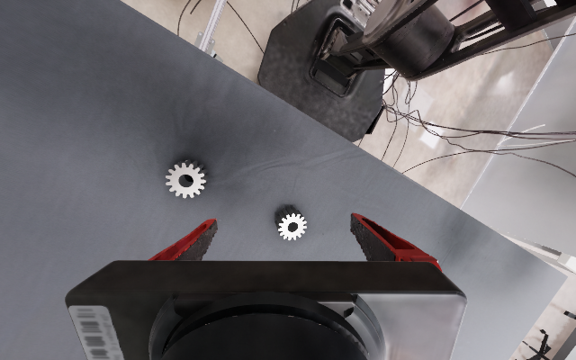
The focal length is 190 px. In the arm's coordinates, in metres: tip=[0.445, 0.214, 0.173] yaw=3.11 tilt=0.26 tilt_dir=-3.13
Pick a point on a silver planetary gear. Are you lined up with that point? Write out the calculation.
Silver planetary gear: at (284, 221)
Going straight down, the gripper lands at: (262, 177)
Error right in the picture ≈ 0.025 m
Error up in the picture ≈ -0.057 m
Picture right, in the arm's axes = (cos(yaw), sin(yaw)) = (cos(3.11), sin(3.11)) = (-1.000, 0.032)
Picture up, in the arm's axes = (-sin(yaw), cos(yaw)) = (-0.032, -1.000)
Move = error right × picture right + error up × picture up = 0.025 × (-1.000, 0.032) + (-0.057) × (-0.032, -1.000) = (-0.023, 0.058) m
Goal = tip + move = (0.445, 0.214) + (-0.023, 0.058) = (0.422, 0.272) m
Distance to move = √((-0.023)² + 0.058²) = 0.062 m
Lined up (within 0.02 m)? 0.062 ≥ 0.02, so no
